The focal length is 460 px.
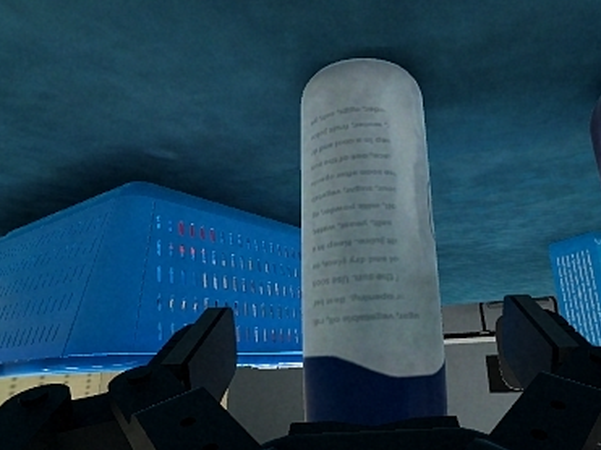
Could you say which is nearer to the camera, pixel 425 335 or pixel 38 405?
pixel 38 405

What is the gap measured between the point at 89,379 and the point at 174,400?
125.9 cm

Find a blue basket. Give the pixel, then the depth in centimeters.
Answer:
(89,321), 24.0 centimeters

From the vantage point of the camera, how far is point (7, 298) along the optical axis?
308 millimetres

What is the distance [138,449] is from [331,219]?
0.283 ft

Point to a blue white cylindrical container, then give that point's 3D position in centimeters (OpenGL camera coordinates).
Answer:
(379, 376), at (2.4, -4.4, -13.4)

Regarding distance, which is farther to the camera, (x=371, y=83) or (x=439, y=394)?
(x=371, y=83)

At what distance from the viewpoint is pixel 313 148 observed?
0.166 metres

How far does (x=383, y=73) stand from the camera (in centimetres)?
16.2

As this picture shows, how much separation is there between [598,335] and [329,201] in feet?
1.227

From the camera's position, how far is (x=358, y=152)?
0.154m

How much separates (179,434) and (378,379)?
0.071 metres

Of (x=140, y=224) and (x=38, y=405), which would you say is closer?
(x=38, y=405)

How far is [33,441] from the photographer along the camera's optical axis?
91 mm

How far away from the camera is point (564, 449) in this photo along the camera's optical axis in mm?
62

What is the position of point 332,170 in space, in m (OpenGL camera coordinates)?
(0.012, 0.019, -0.156)

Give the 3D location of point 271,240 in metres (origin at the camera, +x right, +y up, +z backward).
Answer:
(-0.019, -0.011, -0.349)

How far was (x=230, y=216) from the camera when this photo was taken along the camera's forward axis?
32.8 centimetres

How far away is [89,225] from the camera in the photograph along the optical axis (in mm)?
290
